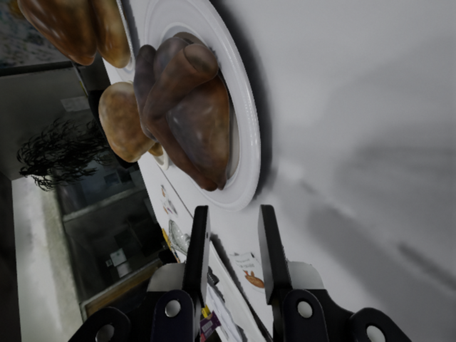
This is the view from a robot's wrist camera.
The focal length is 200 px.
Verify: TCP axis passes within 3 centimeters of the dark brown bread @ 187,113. no
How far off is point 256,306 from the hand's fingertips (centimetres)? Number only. 23.8
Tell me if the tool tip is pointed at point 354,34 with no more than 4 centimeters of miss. no
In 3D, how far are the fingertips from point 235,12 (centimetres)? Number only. 10.9
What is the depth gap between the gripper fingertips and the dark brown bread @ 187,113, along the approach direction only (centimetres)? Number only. 7.2
